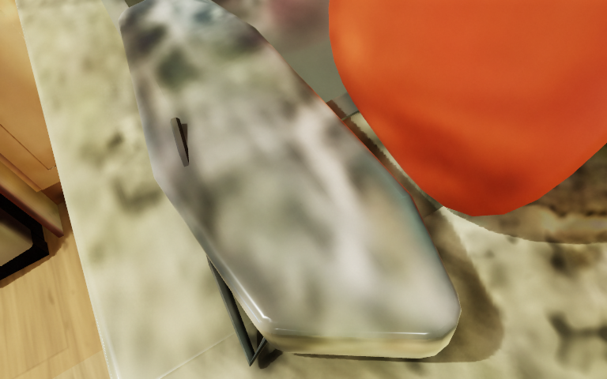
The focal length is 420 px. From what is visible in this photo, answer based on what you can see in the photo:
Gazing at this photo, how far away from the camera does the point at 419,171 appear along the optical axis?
0.689 ft

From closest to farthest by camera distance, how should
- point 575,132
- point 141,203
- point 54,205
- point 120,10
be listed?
1. point 575,132
2. point 141,203
3. point 120,10
4. point 54,205

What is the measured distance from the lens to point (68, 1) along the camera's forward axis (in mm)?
393

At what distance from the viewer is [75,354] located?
1085 mm

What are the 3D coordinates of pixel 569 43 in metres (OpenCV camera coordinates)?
(0.086, -0.048, 0.136)

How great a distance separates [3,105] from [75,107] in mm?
983

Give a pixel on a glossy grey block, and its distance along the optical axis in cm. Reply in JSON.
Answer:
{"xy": [195, 80], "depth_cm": 24.1}

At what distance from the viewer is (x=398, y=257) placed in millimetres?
160

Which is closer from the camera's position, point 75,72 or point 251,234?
point 251,234

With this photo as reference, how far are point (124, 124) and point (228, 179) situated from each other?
0.419 feet

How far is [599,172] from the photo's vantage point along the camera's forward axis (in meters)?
0.21

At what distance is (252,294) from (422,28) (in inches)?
5.55

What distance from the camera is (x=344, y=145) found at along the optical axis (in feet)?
0.64

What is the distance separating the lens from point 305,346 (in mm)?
161

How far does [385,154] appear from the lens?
0.768 feet

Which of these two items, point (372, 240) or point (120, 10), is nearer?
point (372, 240)

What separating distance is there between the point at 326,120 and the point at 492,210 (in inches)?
3.41

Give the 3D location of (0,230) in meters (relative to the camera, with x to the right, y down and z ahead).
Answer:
(-0.801, 0.108, 1.103)
